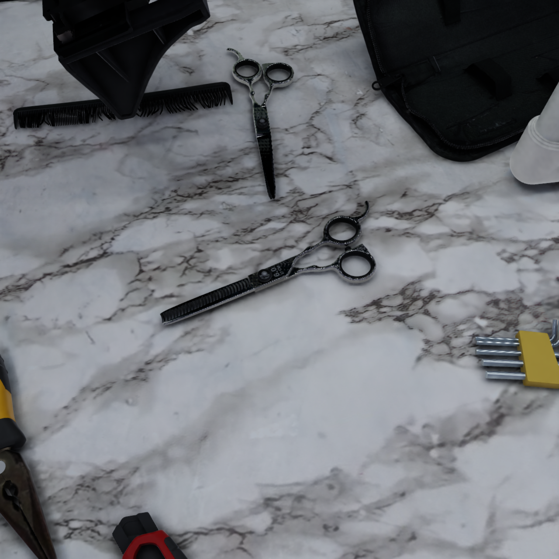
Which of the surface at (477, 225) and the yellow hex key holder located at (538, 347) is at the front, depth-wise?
the yellow hex key holder located at (538, 347)
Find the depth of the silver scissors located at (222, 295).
about 387 millimeters
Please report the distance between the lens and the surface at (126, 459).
about 337 millimeters
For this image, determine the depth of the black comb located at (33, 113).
about 474 millimeters
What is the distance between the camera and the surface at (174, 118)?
about 480 millimeters
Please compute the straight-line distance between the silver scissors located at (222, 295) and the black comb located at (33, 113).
about 230 millimeters
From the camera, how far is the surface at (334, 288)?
about 399 millimeters
